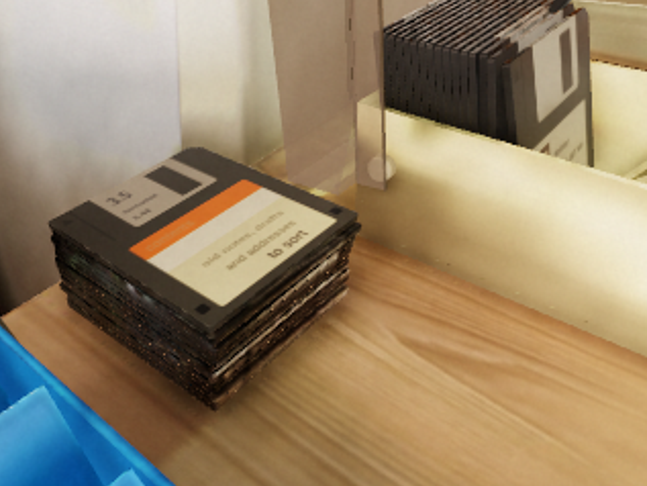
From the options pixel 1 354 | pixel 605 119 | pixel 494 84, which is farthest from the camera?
pixel 605 119

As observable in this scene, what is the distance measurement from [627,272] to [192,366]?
0.578 feet

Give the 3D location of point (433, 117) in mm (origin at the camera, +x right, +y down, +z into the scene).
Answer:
(43, -52, 284)

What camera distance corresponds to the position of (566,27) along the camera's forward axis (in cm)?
31.1

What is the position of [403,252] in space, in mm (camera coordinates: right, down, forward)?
(36, 8, 313)

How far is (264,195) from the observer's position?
0.846ft

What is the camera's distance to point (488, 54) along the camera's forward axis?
0.265 metres

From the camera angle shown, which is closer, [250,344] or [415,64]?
[250,344]

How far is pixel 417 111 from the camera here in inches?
11.29

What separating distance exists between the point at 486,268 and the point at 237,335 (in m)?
0.139

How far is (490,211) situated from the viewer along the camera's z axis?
0.280 metres

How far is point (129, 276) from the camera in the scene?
204 millimetres

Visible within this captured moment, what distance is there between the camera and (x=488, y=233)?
285mm

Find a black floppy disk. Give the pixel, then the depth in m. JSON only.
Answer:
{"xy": [545, 115], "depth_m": 0.300}

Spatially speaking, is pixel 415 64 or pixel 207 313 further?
pixel 415 64

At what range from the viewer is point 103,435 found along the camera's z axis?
119mm

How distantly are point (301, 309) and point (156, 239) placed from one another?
0.067 m

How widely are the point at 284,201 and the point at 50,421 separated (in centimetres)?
16.0
